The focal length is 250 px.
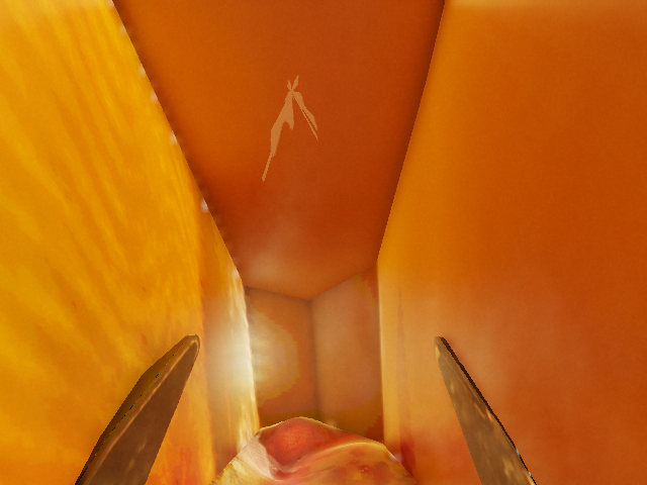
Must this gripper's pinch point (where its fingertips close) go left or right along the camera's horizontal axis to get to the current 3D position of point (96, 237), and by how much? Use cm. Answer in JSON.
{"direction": "left", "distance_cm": 5.0}

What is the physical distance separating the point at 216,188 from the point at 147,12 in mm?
70

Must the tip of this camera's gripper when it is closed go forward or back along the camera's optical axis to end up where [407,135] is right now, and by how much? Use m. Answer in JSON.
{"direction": "forward", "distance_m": 0.020}

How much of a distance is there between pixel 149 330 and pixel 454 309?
90 millimetres

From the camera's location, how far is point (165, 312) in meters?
0.08

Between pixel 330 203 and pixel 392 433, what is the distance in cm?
14.0

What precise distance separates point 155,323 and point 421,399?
0.10m

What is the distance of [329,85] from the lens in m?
0.10

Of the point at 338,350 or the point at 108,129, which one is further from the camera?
the point at 338,350

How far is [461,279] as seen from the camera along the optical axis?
0.07 m

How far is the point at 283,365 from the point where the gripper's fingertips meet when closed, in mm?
144

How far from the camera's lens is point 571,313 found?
37 millimetres

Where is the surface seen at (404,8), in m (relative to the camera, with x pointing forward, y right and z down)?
(0.079, 0.026, -0.074)

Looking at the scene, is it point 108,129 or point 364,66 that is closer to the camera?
point 108,129

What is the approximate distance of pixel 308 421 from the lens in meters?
0.19

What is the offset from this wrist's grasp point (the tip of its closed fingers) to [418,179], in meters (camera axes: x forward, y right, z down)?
(0.013, 0.042, -0.057)

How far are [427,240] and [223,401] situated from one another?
123 millimetres

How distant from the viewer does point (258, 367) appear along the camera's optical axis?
0.20 m

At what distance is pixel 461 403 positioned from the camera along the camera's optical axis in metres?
0.07

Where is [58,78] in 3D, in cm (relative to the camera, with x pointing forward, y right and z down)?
(5.3, -5.7, -3.5)

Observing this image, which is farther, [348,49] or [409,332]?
[409,332]

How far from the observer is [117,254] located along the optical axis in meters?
0.06

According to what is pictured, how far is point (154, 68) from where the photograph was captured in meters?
0.09

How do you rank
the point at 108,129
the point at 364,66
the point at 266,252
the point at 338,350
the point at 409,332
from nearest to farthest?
the point at 108,129 → the point at 364,66 → the point at 409,332 → the point at 266,252 → the point at 338,350

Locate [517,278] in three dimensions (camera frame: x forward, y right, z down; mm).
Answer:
(49, 38, 7)

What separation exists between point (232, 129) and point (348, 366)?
181mm

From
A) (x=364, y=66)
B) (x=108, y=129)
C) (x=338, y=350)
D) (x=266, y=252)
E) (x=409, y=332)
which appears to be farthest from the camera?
(x=338, y=350)
